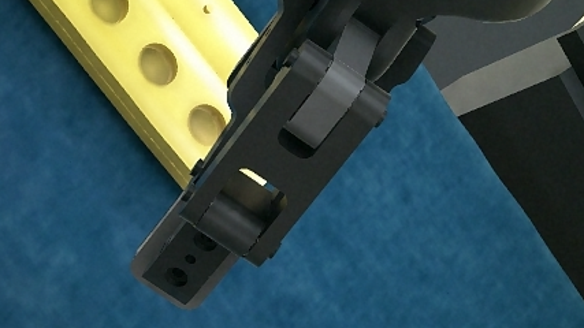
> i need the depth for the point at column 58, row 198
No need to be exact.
Approx. 0.88 m.
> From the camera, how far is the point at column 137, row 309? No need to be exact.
Approx. 0.89 m.
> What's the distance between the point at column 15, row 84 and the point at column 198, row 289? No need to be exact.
Approx. 0.33 m.
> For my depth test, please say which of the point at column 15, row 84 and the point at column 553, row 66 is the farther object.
The point at column 553, row 66.
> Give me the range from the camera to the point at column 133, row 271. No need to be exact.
Approx. 0.58 m.
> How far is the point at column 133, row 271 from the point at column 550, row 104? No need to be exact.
Approx. 0.50 m.
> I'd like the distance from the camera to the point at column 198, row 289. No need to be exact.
Approx. 0.57 m.
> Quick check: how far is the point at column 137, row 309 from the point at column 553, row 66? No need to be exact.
Approx. 0.30 m.
